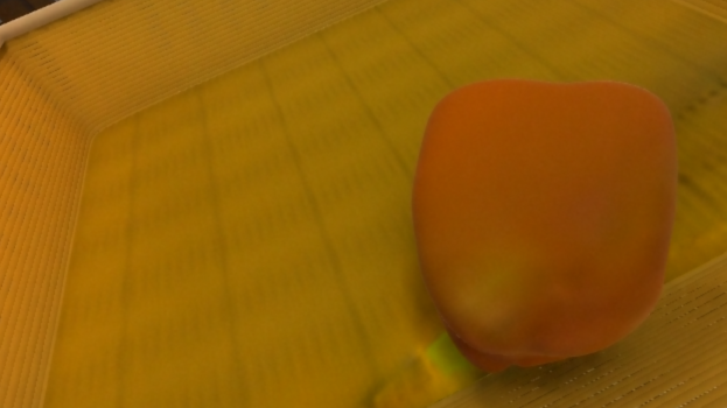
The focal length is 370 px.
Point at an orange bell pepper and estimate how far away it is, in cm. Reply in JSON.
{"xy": [540, 241], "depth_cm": 7.3}
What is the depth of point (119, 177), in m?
0.216
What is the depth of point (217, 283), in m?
0.157
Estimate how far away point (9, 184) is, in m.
0.184
